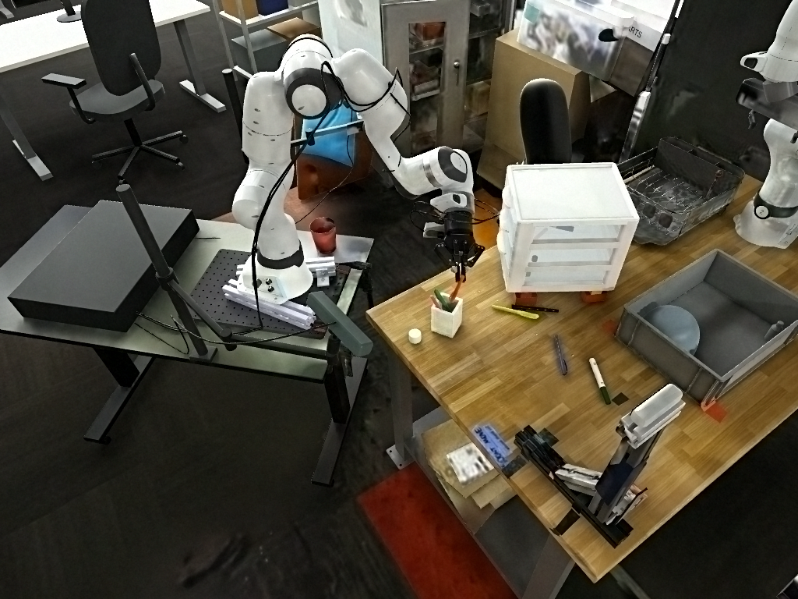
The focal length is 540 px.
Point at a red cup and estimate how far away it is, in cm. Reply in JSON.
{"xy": [322, 235], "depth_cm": 171.2}
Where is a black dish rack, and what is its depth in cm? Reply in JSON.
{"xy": [684, 196], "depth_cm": 188.7}
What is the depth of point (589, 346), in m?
1.486
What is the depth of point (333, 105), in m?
1.119
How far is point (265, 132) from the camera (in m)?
1.192
